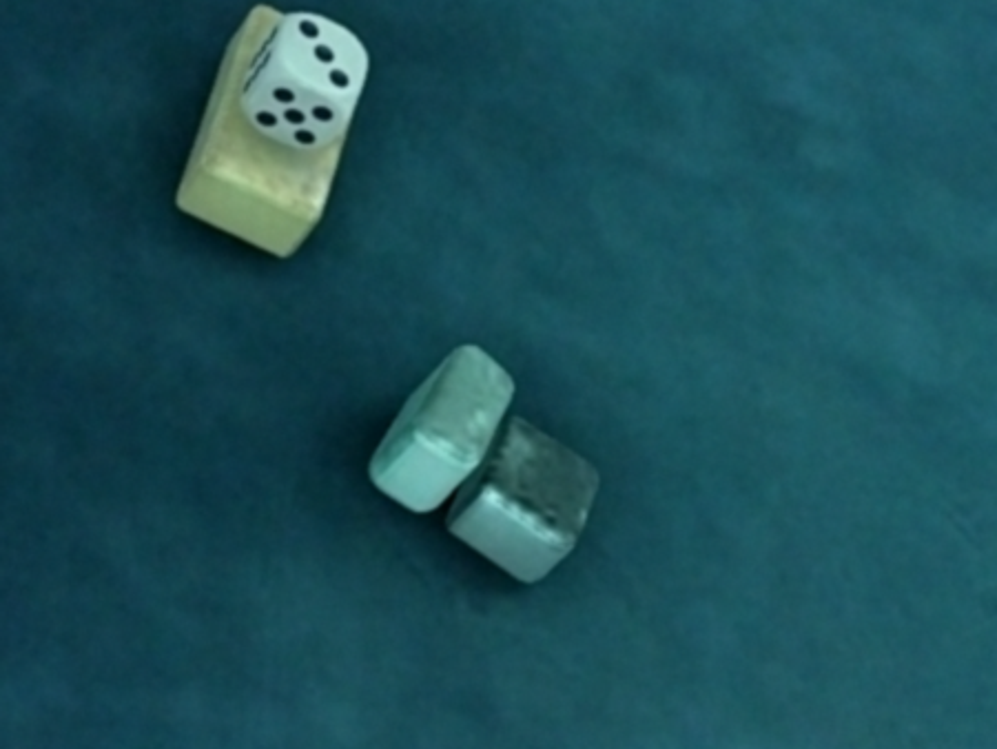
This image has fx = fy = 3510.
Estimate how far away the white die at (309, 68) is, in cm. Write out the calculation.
Real size ≈ 2.4 cm
Endpoints: (275, 139), (333, 22)
Apparent size = √((333 - 275)² + (139 - 22)²) = 131 px
Distance from the camera = focal length · real size / apparent size = 3510 · 2.4 / 131 = 64.3 cm
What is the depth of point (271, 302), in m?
0.644
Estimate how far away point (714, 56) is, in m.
0.735
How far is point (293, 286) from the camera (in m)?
0.648
